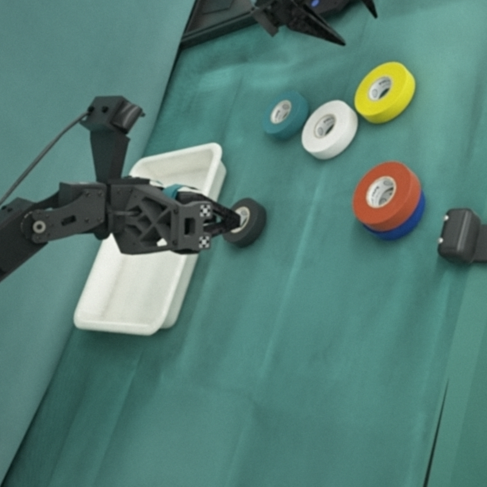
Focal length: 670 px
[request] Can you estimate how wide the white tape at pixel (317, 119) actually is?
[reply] 75 millimetres
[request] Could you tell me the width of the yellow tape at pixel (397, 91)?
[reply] 75 millimetres
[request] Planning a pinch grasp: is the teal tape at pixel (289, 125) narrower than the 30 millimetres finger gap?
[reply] nope
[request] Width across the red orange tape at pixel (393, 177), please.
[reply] 74 millimetres
